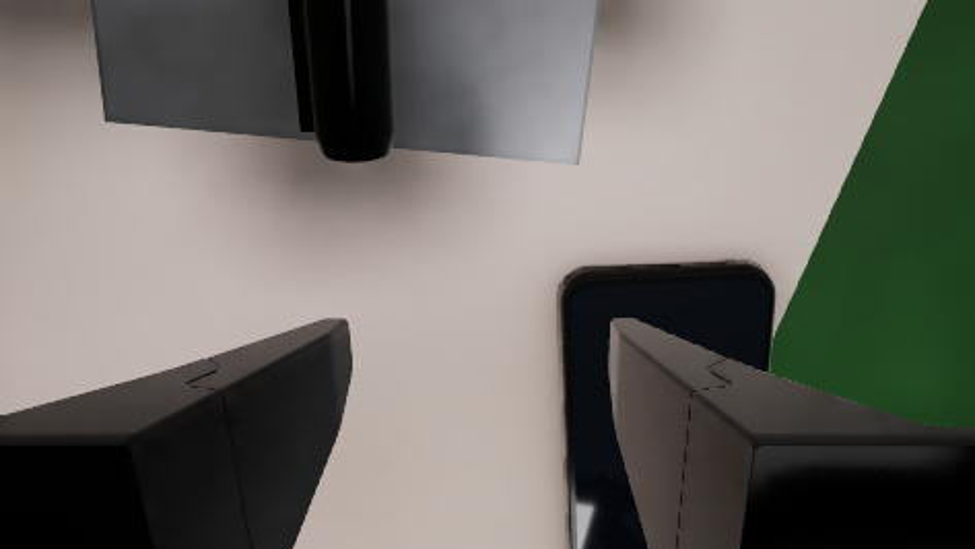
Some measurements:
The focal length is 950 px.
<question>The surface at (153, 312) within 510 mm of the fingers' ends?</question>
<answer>Yes</answer>
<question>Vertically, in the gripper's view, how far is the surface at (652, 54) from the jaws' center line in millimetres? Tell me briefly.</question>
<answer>Looks like 13 mm up.</answer>
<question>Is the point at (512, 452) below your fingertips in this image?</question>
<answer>Yes.</answer>
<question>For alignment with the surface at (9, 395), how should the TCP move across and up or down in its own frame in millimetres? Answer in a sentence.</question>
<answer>183 mm left and 112 mm down should do it.</answer>
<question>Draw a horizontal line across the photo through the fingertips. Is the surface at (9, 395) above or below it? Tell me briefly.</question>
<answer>In the photo, the surface at (9, 395) is below the fingertips.</answer>
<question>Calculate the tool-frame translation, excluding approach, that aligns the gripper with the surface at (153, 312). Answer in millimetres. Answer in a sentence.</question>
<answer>The sideways and vertical offset from the gripper's axis to the surface at (153, 312) is 123 mm left and 78 mm down.</answer>
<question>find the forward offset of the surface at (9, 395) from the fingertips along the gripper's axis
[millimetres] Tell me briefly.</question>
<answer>149 mm ahead.</answer>
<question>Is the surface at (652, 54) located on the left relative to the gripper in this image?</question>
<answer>No</answer>
